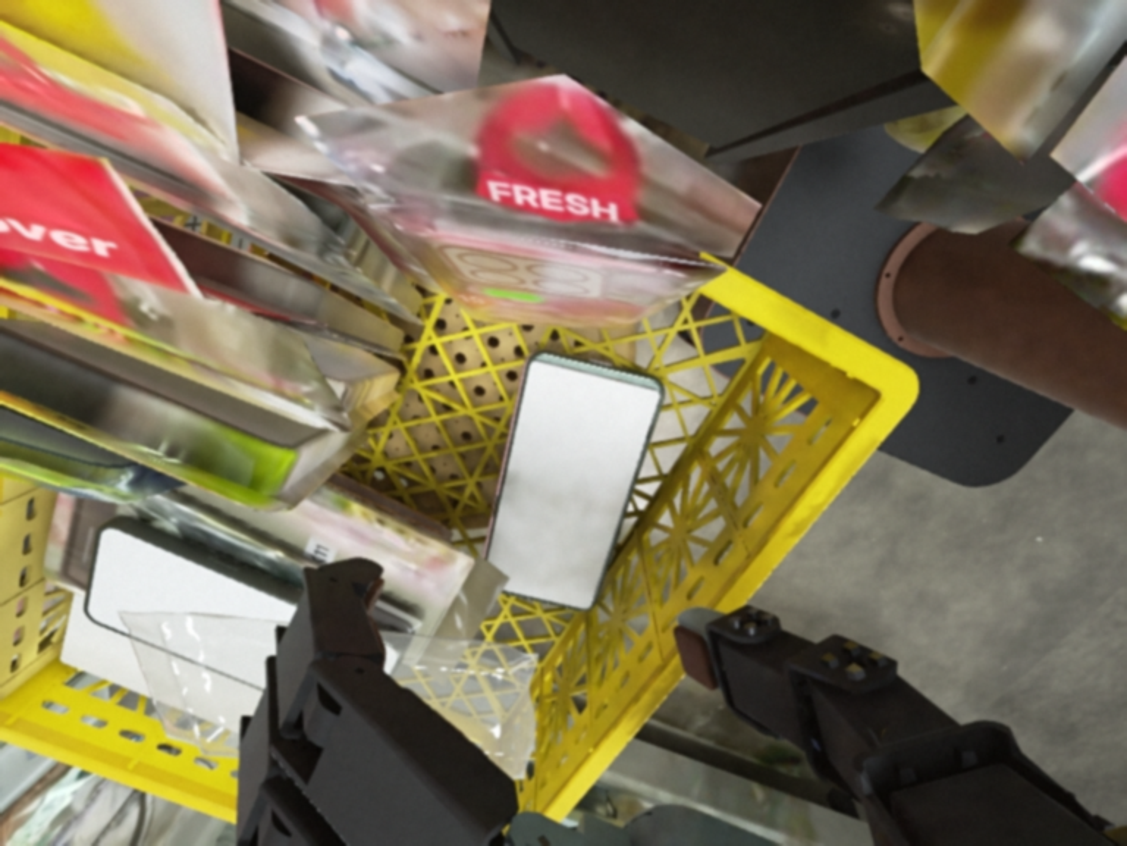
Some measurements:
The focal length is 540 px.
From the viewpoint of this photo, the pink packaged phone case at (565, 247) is 13.4 cm away.
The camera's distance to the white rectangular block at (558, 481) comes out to 32.8 cm.
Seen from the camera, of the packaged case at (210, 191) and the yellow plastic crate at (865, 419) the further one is the yellow plastic crate.
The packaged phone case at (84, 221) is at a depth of 11.6 cm.
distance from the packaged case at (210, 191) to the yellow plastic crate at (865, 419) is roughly 22.5 cm
